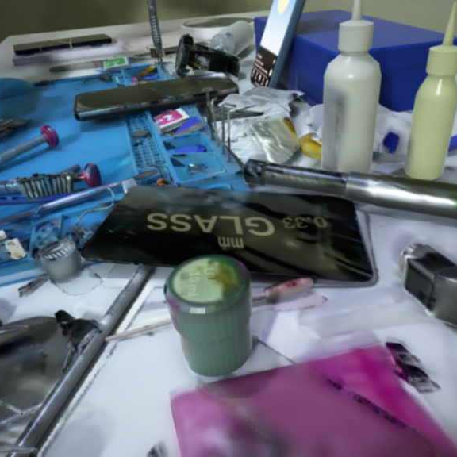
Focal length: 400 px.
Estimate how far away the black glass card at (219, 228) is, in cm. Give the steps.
Physical size ≈ 14.8 cm
Opposite edges: (104, 220), (364, 240)
Apparent size = sqrt((364 - 104)^2 + (240 - 220)^2) = 261 px
Distance from the camera = focal length * physical size / apparent size = 400 * 14.8 / 261 = 22.7 cm
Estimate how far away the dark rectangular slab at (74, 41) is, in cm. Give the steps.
Physical size ≈ 16.3 cm
Opposite edges: (13, 50), (110, 37)
Apparent size = sqrt((110 - 13)^2 + (50 - 37)^2) = 98 px
Distance from the camera = focal length * physical size / apparent size = 400 * 16.3 / 98 = 66.5 cm
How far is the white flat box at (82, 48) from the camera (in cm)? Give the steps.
Physical size ≈ 18.1 cm
Opposite edges: (12, 58), (122, 44)
Apparent size = sqrt((122 - 12)^2 + (58 - 44)^2) = 111 px
Distance from the camera = focal length * physical size / apparent size = 400 * 18.1 / 111 = 65.2 cm
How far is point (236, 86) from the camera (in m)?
0.418
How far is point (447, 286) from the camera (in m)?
0.166
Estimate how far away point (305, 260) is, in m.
0.208
